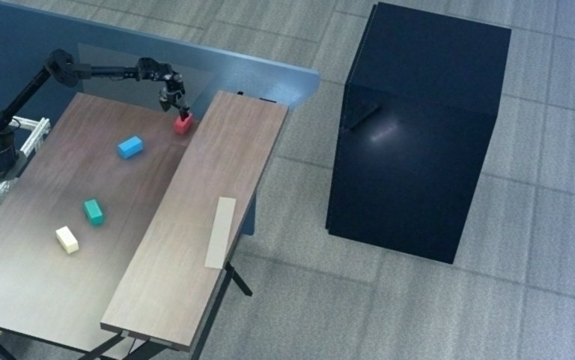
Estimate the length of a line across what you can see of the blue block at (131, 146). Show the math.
True span: about 6.9 cm
Edge pixels: (119, 153), (141, 141)
Apparent span = sqrt((141 - 119)^2 + (153 - 141)^2) = 25 px
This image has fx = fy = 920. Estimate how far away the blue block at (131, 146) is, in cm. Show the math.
Depth = focal length * true span / apparent span = 920 * 6.9 / 25 = 253.9 cm
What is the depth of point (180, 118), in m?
2.471
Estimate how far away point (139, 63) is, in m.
2.314
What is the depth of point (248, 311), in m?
3.007
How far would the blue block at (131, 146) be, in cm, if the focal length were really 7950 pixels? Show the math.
Depth = focal length * true span / apparent span = 7950 * 6.9 / 25 = 2194.2 cm
